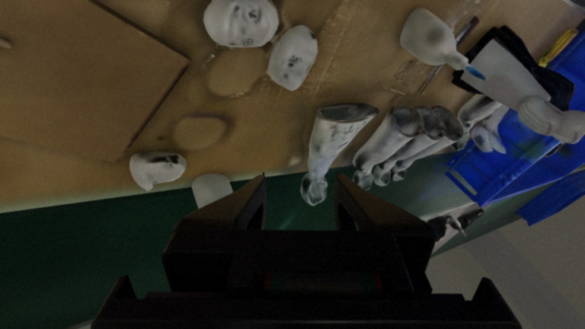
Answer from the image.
Left or right of the gripper: the white glue bottle seen at (419, 40)?

Right.

Camera view: the point at (312, 193) left or right of the gripper?

Right.

gap between jaw tips and the point at (34, 52)?

Approximately 20 cm.

how far do I still have to push forward to be even with the white glue bottle seen at (419, 40)

Approximately 23 cm.

Does the end effector need a leftward or rightward shift to align with the point at (37, 32)?

Left.

How far must I push the gripper forward so the fingertips line up with the point at (37, 32)?

Approximately 8 cm.

My hand camera: how far up or down to the white glue bottle seen at (419, 40) from my aim?

4 cm up.

